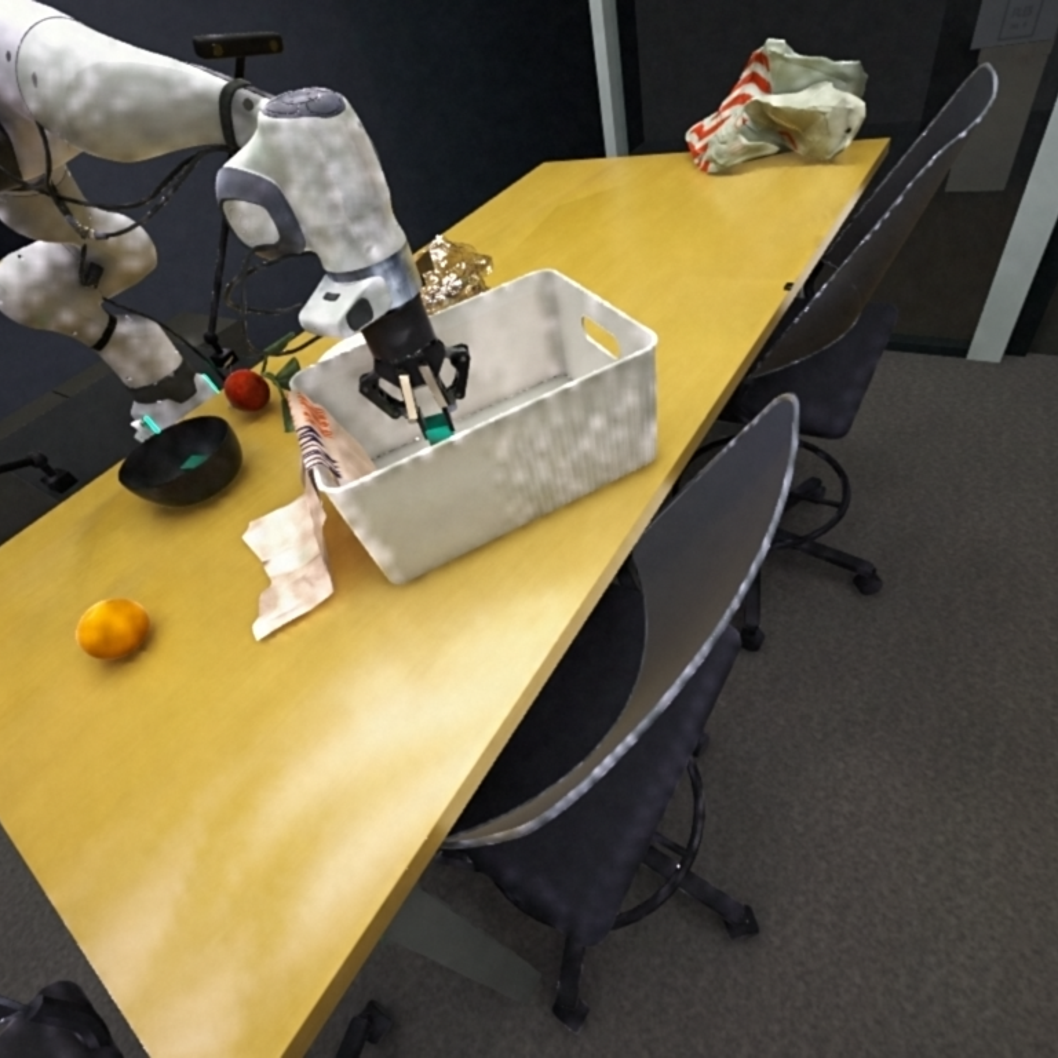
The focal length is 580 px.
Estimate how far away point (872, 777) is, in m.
1.33
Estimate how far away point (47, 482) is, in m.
1.15
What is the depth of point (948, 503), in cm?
179.4
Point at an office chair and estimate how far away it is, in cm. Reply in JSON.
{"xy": [573, 847], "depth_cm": 70.6}
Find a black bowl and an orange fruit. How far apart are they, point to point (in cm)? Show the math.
Black bowl: at (161, 474), depth ≈ 93.2 cm
Orange fruit: at (127, 626), depth ≈ 66.8 cm
Offset across the image ≈ 23.5 cm
Depth offset = 93.2 − 66.8 = 26.4 cm
Total distance = √(offset across the image² + depth offset²) = √(23.5² + 26.4²) = 35.3 cm
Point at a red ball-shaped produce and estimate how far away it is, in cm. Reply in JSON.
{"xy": [240, 387], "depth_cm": 98.9}
